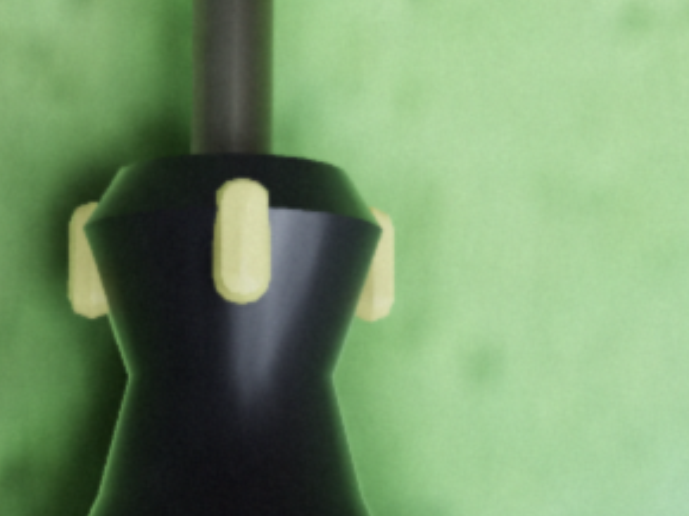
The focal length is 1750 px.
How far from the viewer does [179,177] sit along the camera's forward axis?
4.45 inches

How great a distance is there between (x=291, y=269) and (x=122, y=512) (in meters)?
0.019

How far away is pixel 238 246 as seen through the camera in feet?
0.360

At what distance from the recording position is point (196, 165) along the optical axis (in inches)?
4.46

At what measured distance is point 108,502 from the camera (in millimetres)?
114

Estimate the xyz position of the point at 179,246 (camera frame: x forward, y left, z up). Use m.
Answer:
(0.112, 0.011, 0.001)

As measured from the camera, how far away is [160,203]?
0.367 feet

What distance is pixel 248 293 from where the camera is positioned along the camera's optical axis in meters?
0.110

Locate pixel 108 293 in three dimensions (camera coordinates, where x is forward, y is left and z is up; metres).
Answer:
(0.117, 0.016, -0.002)

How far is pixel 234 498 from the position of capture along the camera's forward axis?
109 millimetres

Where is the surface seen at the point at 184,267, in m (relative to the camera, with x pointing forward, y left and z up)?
(0.112, 0.010, -0.001)

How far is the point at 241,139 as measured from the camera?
11.9 centimetres

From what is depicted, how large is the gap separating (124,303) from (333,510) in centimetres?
1.9

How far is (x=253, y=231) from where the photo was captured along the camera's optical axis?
110mm
